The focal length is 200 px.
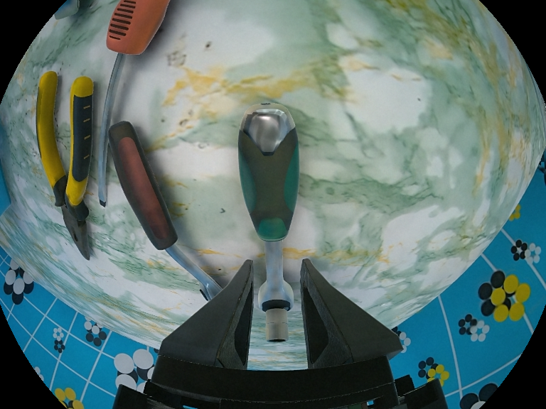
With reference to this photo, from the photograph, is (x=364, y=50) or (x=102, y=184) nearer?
(x=364, y=50)

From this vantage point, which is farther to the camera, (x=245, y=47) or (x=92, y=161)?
(x=92, y=161)

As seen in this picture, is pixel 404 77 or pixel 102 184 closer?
pixel 404 77

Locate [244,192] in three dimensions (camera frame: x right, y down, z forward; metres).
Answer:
(-0.012, -0.005, 0.083)

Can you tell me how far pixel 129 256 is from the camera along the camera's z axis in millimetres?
132

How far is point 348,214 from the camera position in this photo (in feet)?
0.36

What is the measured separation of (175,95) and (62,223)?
6.90 inches

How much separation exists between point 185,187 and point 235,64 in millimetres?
66

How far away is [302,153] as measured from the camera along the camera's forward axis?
0.09 meters

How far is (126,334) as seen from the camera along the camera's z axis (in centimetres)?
29.5

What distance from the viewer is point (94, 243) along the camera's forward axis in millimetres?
126

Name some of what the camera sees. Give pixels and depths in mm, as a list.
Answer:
- silver socket [279,323]: 126 mm
- red handled ratchet wrench [126,170]: 69 mm

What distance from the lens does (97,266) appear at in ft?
0.48

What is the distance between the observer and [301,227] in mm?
115

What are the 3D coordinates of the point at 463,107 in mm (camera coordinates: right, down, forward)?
(113, -57, 69)

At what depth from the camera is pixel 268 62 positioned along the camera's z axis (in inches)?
2.64

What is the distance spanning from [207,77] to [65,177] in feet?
0.41

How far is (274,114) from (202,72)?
0.04m
